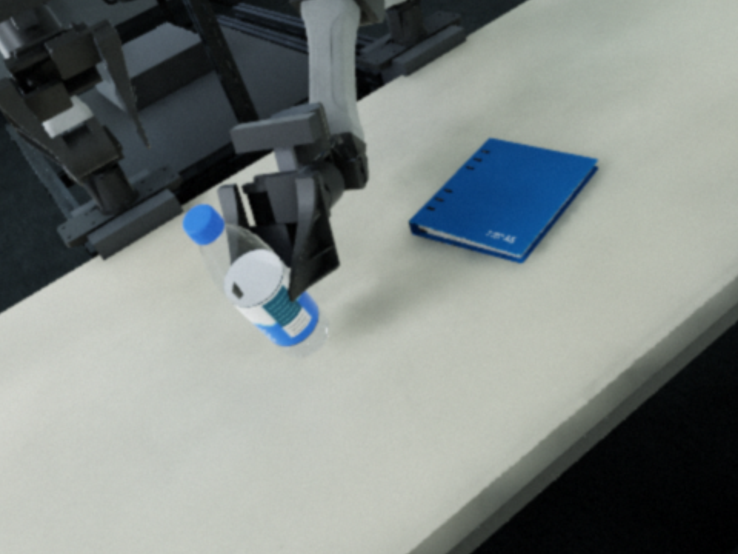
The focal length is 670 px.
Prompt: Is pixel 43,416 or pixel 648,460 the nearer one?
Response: Between pixel 43,416 and pixel 648,460, the one closer to the camera is pixel 43,416.

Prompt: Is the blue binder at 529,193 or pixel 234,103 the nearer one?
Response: Between the blue binder at 529,193 and pixel 234,103, the one closer to the camera is the blue binder at 529,193.

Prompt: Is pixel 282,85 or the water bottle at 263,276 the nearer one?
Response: Between pixel 282,85 and the water bottle at 263,276, the one closer to the camera is the water bottle at 263,276.

